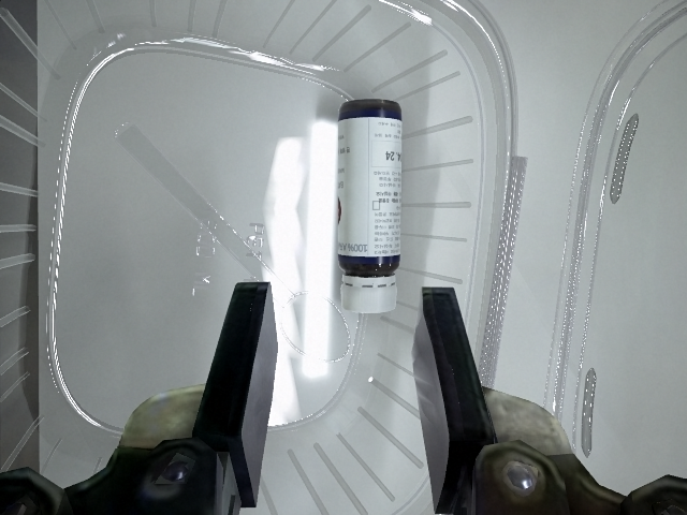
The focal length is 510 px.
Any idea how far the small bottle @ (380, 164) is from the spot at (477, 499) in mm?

134 millimeters

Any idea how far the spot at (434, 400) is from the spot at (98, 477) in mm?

53 millimeters

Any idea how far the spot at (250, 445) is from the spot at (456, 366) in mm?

37 millimeters

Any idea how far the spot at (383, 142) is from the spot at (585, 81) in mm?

129 millimeters

